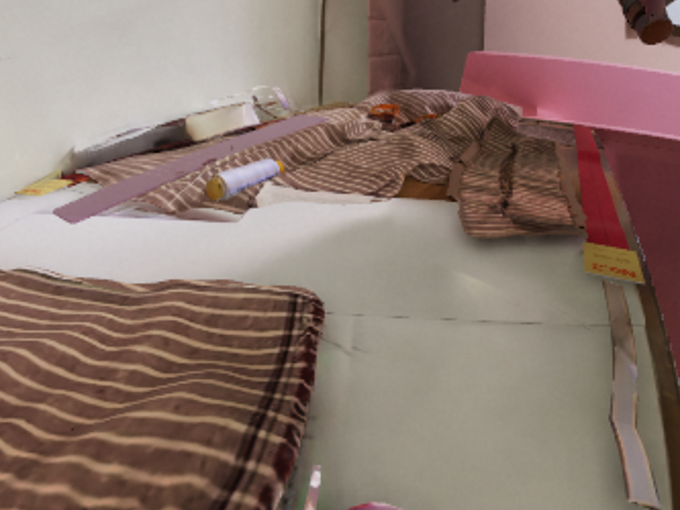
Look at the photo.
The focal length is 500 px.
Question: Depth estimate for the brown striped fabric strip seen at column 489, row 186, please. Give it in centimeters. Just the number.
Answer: 35.8

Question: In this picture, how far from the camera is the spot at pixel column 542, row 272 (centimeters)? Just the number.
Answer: 22.6

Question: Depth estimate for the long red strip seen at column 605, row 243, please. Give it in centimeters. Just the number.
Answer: 25.8

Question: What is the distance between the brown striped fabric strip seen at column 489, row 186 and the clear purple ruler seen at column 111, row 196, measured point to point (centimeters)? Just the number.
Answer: 27.0

